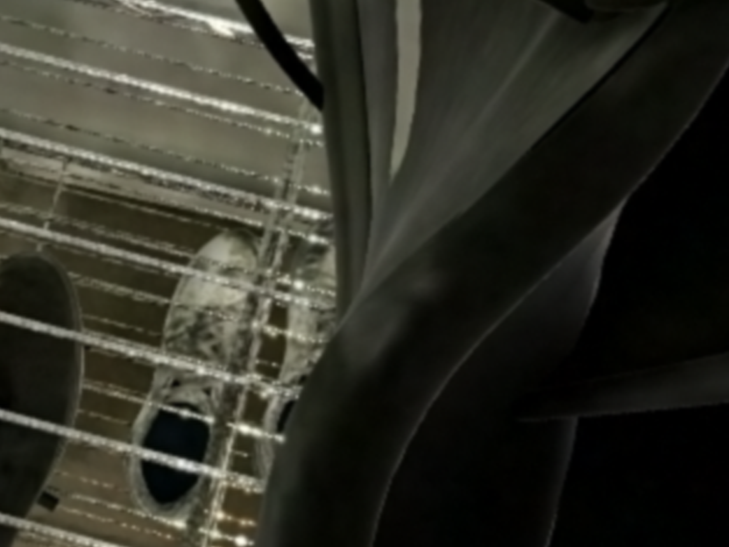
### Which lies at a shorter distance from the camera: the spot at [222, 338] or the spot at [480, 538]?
It looks like the spot at [480, 538] is nearer.

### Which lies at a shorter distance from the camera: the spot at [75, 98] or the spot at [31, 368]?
It looks like the spot at [31, 368] is nearer.

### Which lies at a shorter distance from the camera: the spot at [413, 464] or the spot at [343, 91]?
It looks like the spot at [413, 464] is nearer.

